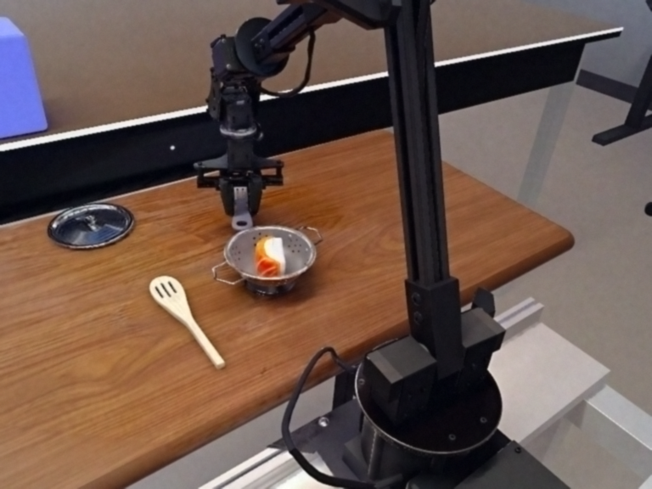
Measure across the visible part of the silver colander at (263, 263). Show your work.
True size: about 8.2 cm
Opposite edges: (254, 292), (277, 225)
Apparent size = sqrt((277 - 254)^2 + (292 - 225)^2) = 71 px
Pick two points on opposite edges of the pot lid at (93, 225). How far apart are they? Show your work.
True size: about 9.8 cm
Opposite edges: (48, 225), (133, 225)
Apparent size = 133 - 48 = 85 px
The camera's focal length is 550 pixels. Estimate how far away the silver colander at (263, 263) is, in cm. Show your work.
Depth = focal length * true size / apparent size = 550 * 8.2 / 71 = 63.5 cm
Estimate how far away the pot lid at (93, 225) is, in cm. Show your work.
Depth = focal length * true size / apparent size = 550 * 9.8 / 85 = 63.4 cm
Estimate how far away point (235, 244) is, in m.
0.602
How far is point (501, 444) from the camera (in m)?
0.407
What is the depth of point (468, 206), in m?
0.769
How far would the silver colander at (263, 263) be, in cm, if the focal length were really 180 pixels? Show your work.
Depth = focal length * true size / apparent size = 180 * 8.2 / 71 = 20.8 cm
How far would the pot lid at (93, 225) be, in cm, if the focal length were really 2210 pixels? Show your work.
Depth = focal length * true size / apparent size = 2210 * 9.8 / 85 = 254.8 cm
